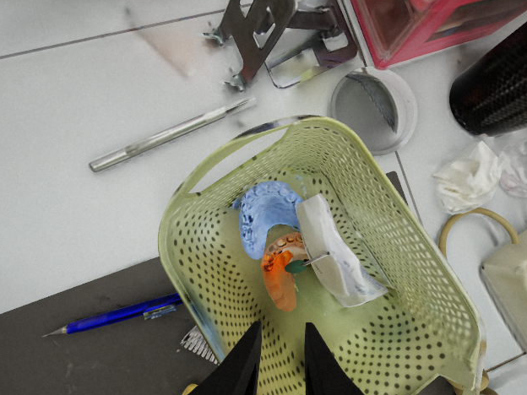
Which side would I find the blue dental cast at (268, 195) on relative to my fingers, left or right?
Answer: Should be left.
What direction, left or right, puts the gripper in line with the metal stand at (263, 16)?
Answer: Left for the metal stand at (263, 16).
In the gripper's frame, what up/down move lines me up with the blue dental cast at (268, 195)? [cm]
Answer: Move the gripper 4.1cm up.
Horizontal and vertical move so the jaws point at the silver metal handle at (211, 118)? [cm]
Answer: 6.5cm to the left and 10.0cm up.
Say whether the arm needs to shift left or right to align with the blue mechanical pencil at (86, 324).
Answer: Left.
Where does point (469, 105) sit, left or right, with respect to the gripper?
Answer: That's right.
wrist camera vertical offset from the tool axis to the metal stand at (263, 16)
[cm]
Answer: Offset is 17.0cm up.
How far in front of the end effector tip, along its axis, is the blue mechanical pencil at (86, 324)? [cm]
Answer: Around 6.0cm to go.
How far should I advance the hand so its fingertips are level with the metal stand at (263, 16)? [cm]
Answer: Approx. 11.5cm.
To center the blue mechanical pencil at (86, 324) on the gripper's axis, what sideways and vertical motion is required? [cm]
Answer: Go 15.2cm to the left and 5.2cm down.
